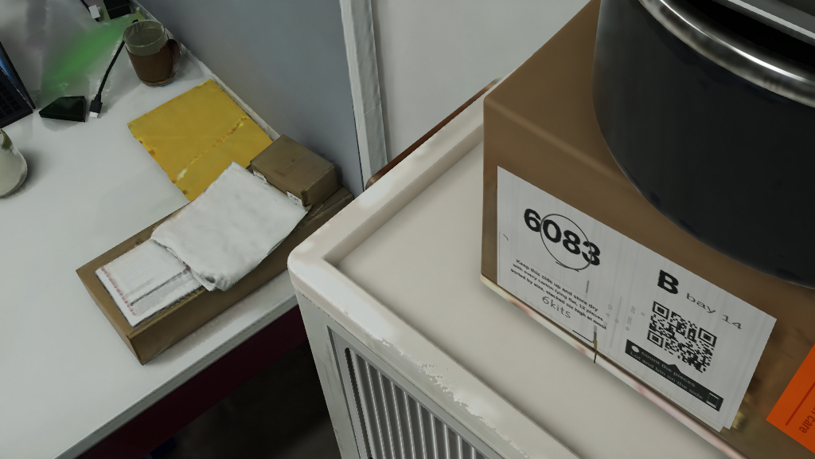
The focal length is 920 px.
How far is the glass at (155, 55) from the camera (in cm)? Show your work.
Real size ≈ 13.7 cm
Opposite edges: (140, 20), (167, 83)
Size in the image = √((167 − 140)² + (83 − 20)²) = 69 px
Distance from the camera = focal length × real size ÷ size in the image = 920 × 13.7 ÷ 69 = 182.7 cm
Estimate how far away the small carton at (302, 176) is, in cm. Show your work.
Real size ≈ 13.9 cm
Opposite edges: (266, 147), (328, 196)
Size in the image = √((328 − 266)² + (196 − 147)²) = 79 px
Distance from the camera = focal length × real size ÷ size in the image = 920 × 13.9 ÷ 79 = 161.9 cm
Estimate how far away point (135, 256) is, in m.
1.539
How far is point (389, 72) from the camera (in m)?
1.357
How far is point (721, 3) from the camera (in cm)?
30.2
